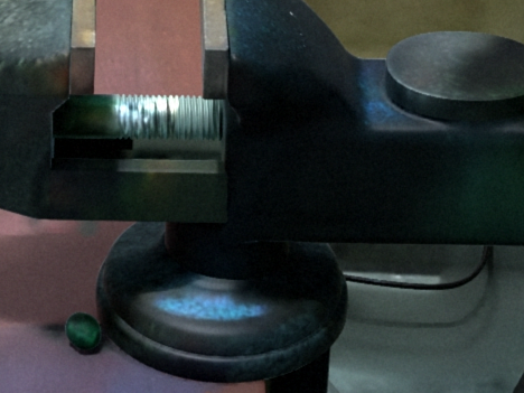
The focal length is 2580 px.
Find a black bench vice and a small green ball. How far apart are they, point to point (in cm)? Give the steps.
Black bench vice: pixel (365, 172), depth ~ 73.4 cm
Small green ball: pixel (78, 335), depth ~ 75.8 cm
Offset in the image plane ~ 9.6 cm
Depth offset = 75.8 - 73.4 = 2.4 cm
Total distance = sqrt(offset in the image plane**2 + depth offset**2) = sqrt(9.6**2 + 2.4**2) = 9.9 cm
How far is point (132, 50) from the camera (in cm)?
90.9
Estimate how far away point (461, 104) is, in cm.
72.6
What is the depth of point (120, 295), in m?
0.762
